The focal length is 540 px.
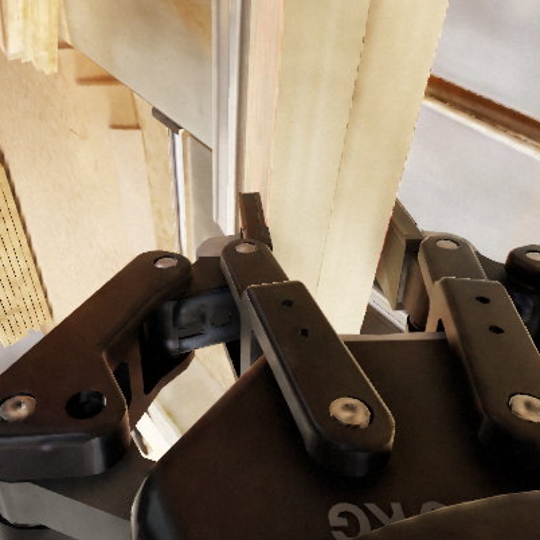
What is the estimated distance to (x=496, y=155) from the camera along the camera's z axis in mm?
279

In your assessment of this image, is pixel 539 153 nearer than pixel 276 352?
No

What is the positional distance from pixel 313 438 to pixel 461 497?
0.78 inches

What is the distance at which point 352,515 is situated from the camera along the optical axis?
0.228ft

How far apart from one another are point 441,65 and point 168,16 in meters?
0.268

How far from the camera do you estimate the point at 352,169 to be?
13.4 centimetres

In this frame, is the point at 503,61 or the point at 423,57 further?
the point at 503,61

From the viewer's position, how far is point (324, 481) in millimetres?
74

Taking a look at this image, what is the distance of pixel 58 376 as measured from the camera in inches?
3.30

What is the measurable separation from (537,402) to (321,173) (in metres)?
0.071

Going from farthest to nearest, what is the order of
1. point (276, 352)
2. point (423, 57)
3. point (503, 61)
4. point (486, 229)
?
point (486, 229)
point (503, 61)
point (423, 57)
point (276, 352)

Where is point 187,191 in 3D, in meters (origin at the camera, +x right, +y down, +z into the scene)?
(-0.090, -0.085, 0.570)

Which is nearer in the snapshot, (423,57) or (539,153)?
(423,57)

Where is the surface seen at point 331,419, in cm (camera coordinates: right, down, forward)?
(0.8, 2.0, 7.4)

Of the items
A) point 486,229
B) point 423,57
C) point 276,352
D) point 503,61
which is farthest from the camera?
point 486,229

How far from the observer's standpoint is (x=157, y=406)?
707 mm

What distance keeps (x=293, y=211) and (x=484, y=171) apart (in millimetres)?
186

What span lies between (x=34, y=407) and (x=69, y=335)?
1.7 centimetres

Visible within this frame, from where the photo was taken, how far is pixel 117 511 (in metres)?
0.075

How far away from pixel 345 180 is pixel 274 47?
1.48 inches

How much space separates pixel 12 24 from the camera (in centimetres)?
59.7

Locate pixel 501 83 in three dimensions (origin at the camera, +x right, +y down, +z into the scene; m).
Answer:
(0.110, -0.089, 0.260)

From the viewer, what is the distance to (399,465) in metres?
0.077
